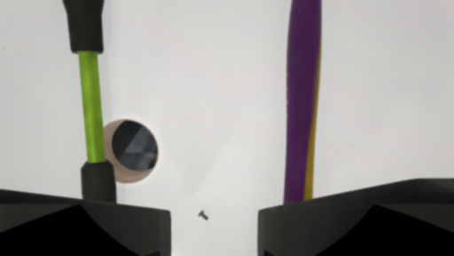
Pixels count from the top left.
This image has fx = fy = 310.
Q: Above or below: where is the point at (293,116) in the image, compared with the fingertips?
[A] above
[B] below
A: A
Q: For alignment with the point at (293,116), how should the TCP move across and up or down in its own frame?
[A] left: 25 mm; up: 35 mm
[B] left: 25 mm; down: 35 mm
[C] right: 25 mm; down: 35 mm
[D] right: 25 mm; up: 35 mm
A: D
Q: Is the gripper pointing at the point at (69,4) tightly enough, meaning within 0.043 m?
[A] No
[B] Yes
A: A
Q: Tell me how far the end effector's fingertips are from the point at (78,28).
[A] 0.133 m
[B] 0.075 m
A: B
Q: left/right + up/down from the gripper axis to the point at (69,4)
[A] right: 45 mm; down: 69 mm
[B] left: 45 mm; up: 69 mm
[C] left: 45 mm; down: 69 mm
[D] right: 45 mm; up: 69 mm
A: B
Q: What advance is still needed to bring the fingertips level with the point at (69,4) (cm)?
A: 0.8 cm
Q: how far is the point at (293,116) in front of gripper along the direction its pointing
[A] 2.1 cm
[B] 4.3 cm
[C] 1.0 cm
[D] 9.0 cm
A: C
